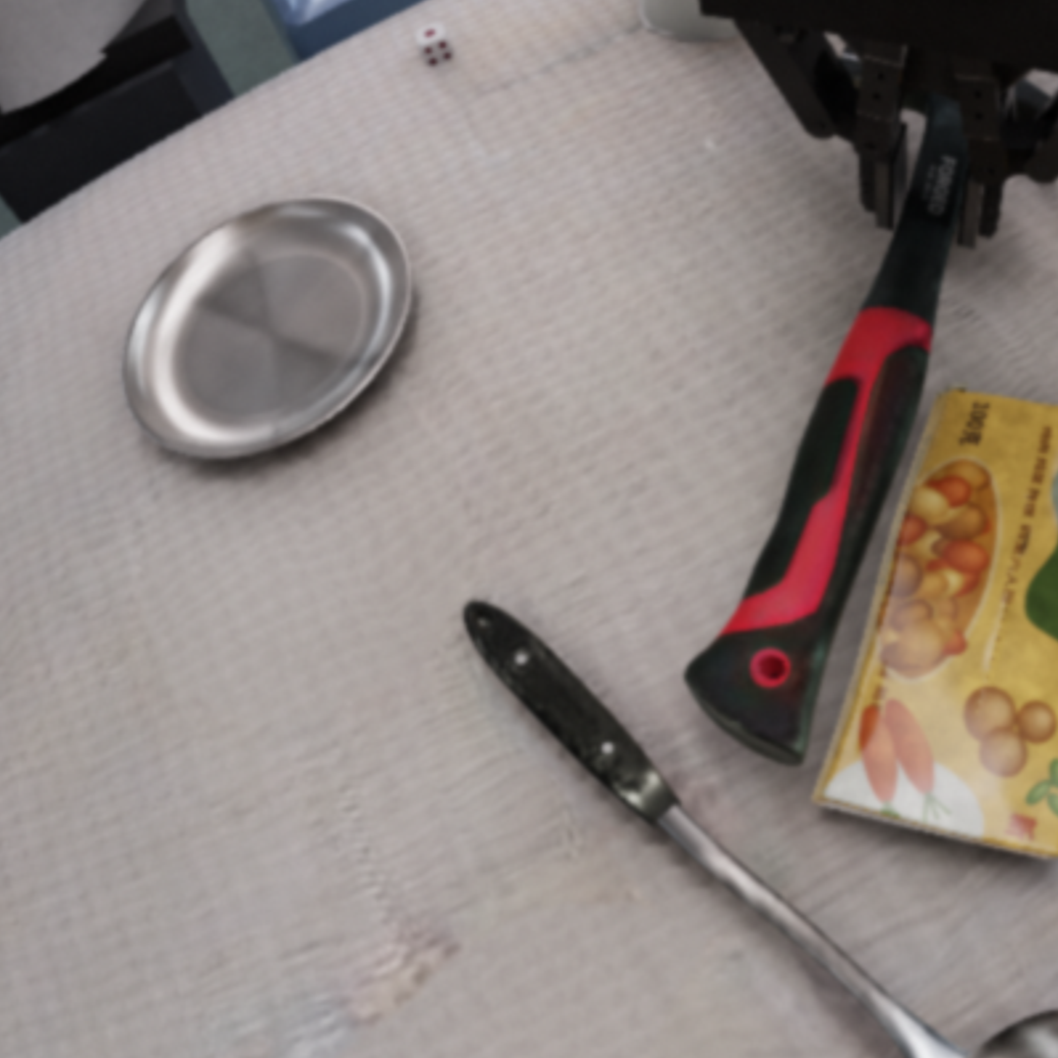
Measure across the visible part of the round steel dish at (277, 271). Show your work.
Real size ~ 13.9 cm
Edge pixels: (152, 439), (379, 213)
Size in pixels = sqrt((379 - 152)**2 + (439 - 213)**2) = 320 px
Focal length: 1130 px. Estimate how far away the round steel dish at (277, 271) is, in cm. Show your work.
Distance from the camera = focal length * real size / size in pixels = 1130 * 13.9 / 320 = 49.1 cm
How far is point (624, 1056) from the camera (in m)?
0.290
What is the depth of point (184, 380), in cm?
47.6
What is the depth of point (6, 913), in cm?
35.5
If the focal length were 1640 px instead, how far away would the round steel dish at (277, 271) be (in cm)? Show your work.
Distance from the camera = focal length * real size / size in pixels = 1640 * 13.9 / 320 = 71.2 cm
